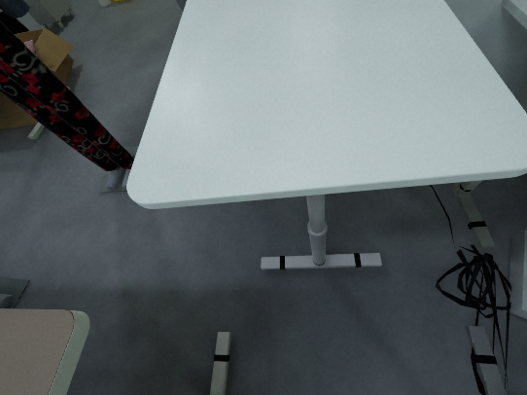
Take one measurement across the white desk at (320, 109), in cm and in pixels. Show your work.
Real span ≈ 60.4 cm
Opposite edges: (150, 109), (525, 109)
Span in the image = 525 − 150 = 375 px
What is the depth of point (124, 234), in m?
1.38
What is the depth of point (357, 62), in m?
0.46
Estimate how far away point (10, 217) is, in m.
1.58
